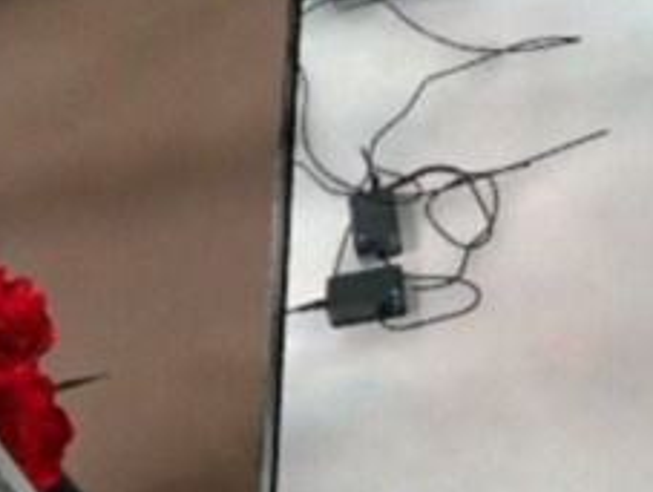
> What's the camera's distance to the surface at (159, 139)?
4.9ft.
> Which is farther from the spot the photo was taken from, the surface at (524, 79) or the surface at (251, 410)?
The surface at (524, 79).
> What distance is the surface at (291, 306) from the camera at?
4.0ft.
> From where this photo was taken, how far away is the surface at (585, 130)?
4.3ft.
